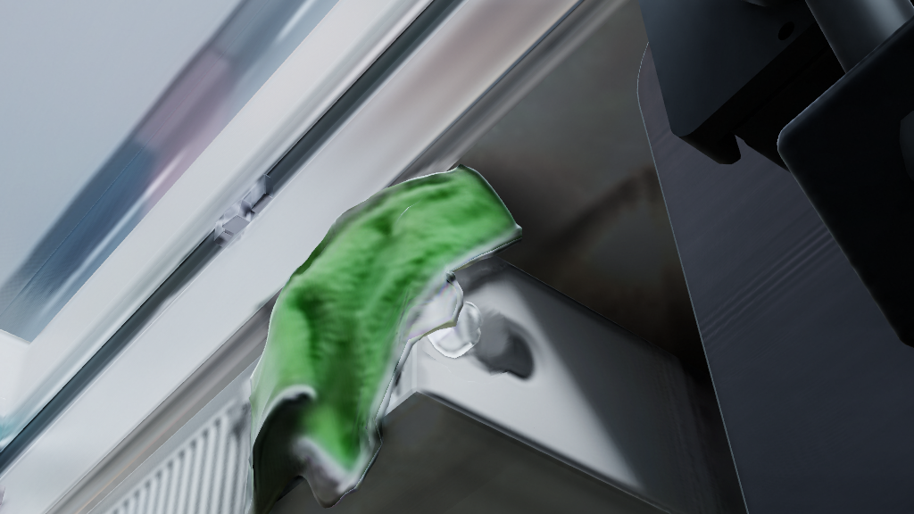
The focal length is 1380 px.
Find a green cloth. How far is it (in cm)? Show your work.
Location: (374, 302)
Edges: (245, 504), (466, 166)
Span in the image = √((466 - 245)² + (504 - 166)²) = 404 px
Real span ≈ 19.6 cm
Depth = focal length · real span / span in the image = 1380 · 19.6 / 404 = 67.0 cm
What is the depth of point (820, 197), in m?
0.211
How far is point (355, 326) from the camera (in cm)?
65.0
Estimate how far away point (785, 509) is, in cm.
40.0
